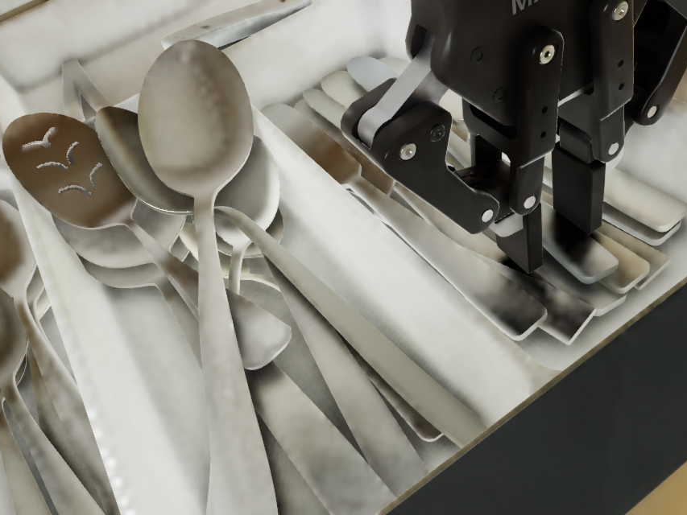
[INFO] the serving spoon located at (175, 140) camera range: 30.2 centimeters.
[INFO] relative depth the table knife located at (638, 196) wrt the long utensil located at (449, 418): 4.2 centimeters.
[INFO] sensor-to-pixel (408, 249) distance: 21.0 centimeters.
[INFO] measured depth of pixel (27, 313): 26.7 centimeters.
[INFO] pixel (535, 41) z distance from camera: 15.9 centimeters.
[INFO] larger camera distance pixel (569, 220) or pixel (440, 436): Pixel (569, 220).
